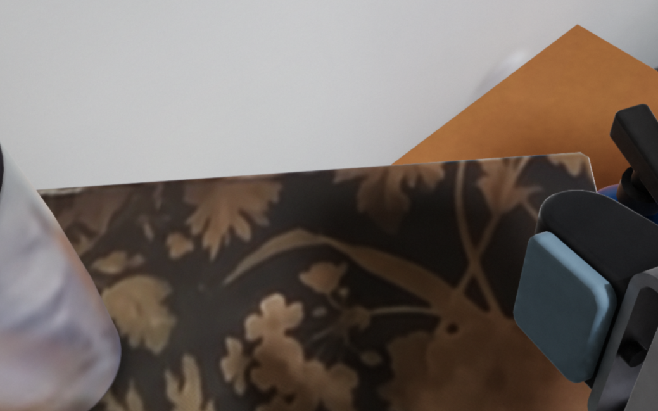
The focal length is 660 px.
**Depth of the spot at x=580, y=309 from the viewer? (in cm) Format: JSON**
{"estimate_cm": 10.6}

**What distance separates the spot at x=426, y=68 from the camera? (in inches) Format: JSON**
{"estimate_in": 24.6}

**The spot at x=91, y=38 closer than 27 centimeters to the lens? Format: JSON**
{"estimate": false}

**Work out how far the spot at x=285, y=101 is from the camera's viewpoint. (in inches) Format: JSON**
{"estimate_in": 21.2}

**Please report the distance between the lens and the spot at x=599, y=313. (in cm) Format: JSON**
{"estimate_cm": 10.2}

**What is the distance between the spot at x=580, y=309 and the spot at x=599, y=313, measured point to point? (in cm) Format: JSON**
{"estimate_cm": 0.4}

